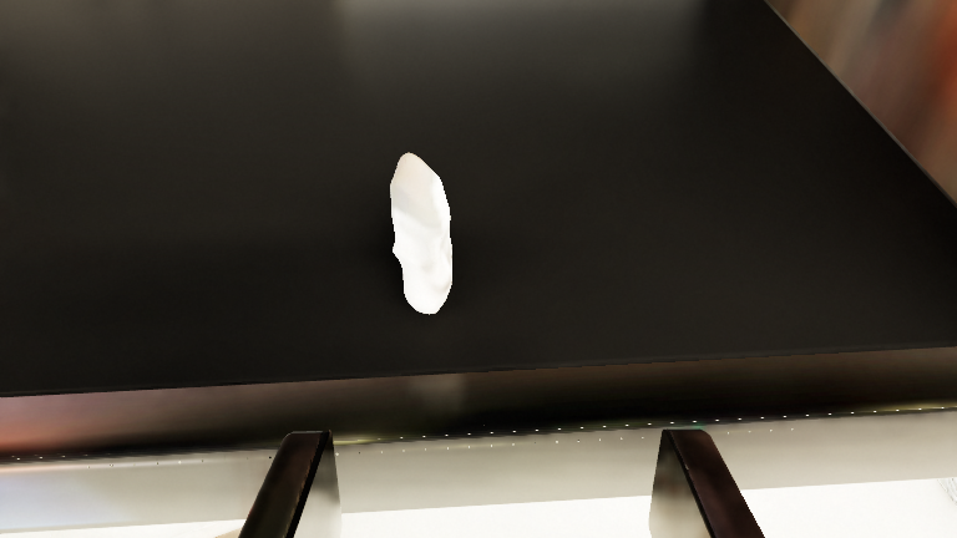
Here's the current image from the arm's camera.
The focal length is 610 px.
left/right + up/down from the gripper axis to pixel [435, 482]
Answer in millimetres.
It's 16 mm left and 65 mm down in the gripper's frame.
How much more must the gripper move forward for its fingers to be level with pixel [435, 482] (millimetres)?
About 64 mm, forward only.
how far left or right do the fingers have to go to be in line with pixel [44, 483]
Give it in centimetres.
Close to 12.7 cm left.
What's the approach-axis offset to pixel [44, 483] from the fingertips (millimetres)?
53 mm from the fingertips.
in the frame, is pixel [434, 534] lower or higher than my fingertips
In the frame, pixel [434, 534] appears lower than the fingertips.
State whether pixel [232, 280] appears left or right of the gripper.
From what I can see, left.
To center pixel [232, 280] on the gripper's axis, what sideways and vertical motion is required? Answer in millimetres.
The sideways and vertical offset from the gripper's axis to pixel [232, 280] is 89 mm left and 17 mm down.
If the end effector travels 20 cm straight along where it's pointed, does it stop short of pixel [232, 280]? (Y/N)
N.
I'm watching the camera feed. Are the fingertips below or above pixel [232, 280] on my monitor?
In the picture, the fingertips are below pixel [232, 280].
